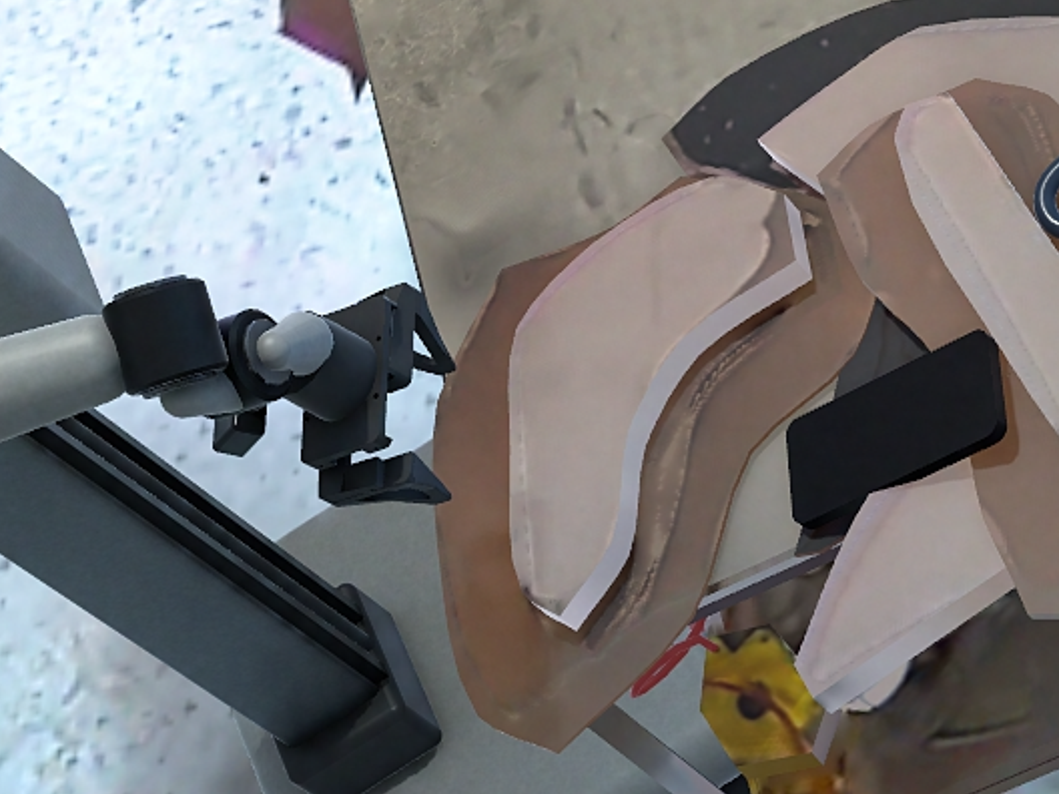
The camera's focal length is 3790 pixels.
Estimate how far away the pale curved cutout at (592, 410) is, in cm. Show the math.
True size ≈ 28.8 cm
Edges: (511, 537), (743, 180)
Size in pixels = √((743 - 511)² + (537 - 180)²) = 426 px
Distance from the camera = focal length · true size / size in pixels = 3790 · 28.8 / 426 = 256.2 cm
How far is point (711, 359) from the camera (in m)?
2.54
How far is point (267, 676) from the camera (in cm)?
333.7
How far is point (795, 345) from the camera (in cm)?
251.5
